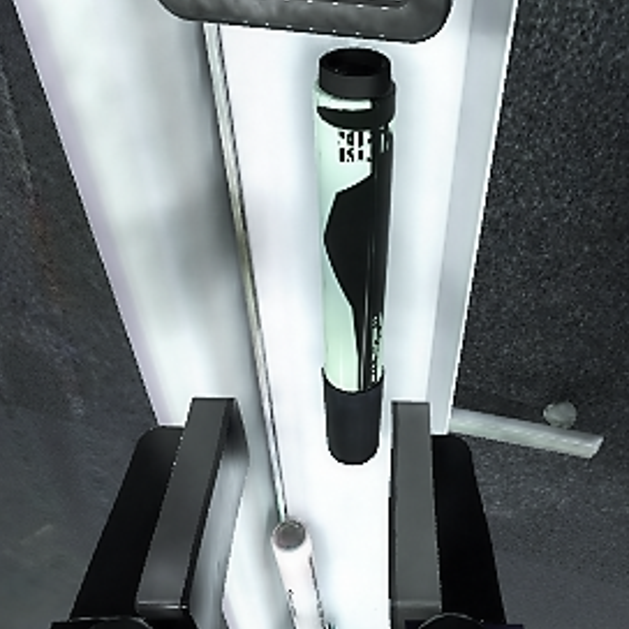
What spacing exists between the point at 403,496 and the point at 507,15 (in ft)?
0.290

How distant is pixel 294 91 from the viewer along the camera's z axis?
0.484 feet

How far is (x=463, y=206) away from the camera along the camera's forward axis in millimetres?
151

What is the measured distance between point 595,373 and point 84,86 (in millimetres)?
1260

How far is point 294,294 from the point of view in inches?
7.63

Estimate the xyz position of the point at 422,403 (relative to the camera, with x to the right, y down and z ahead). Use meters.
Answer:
(0.020, 0.015, 0.112)

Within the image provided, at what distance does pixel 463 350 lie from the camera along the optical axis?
4.230 feet

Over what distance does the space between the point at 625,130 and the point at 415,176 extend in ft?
2.874

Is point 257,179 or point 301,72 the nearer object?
point 301,72

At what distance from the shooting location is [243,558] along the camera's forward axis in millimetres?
280

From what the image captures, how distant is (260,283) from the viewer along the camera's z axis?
194mm

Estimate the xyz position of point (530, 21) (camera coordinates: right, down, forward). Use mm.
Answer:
(293, -393, 823)

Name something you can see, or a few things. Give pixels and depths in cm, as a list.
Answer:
- white marker (287,539): 28.1 cm

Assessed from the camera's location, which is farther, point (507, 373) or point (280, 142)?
point (507, 373)

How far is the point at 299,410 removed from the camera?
234 mm

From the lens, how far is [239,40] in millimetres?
143

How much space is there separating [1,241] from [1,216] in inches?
3.11

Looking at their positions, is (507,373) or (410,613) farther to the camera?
(507,373)
